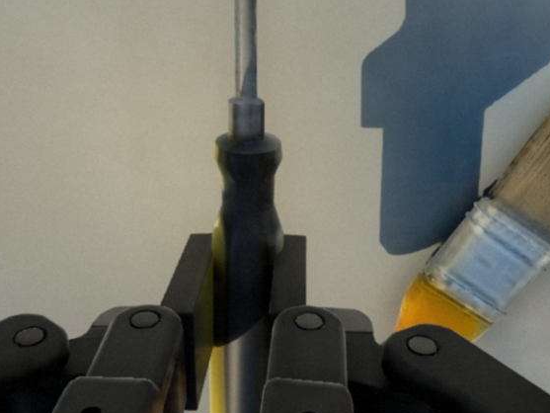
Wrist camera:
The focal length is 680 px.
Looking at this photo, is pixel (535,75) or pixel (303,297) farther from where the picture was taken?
pixel (535,75)
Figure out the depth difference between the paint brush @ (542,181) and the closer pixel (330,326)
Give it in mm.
77 millimetres
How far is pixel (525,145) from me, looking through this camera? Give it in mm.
194 millimetres
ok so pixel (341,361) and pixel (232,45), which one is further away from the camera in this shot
pixel (232,45)
